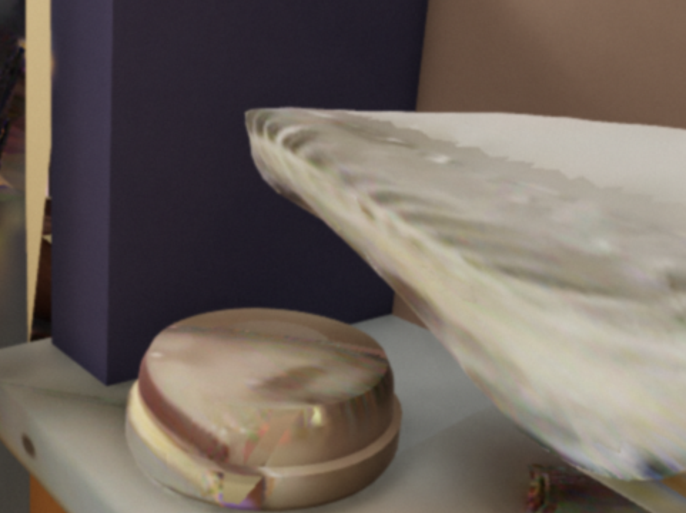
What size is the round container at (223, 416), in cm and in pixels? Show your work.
Physical span ≈ 13.2 cm
Opposite edges: (126, 400), (400, 419)
Apparent span = √((400 - 126)² + (419 - 400)²) = 275 px
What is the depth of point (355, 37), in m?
0.480
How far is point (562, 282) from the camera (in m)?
0.233
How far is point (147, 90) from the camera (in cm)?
39.6
